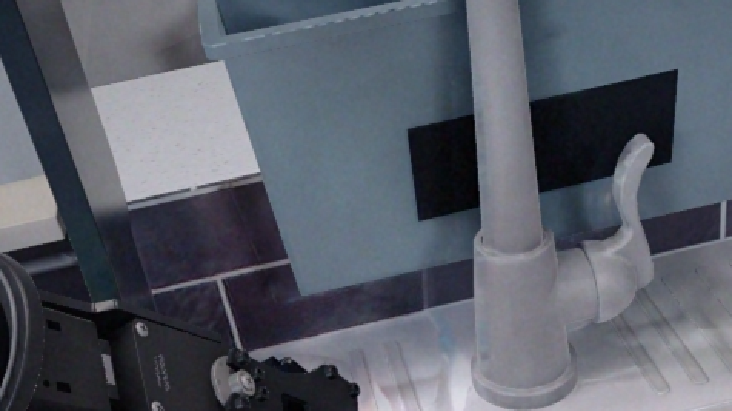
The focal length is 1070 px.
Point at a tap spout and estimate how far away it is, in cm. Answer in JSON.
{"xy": [497, 116], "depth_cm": 41.0}
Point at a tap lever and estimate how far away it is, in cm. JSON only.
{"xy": [623, 250], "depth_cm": 46.3}
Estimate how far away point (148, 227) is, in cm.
48.9
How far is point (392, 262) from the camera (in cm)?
48.5
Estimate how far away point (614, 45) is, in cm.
43.6
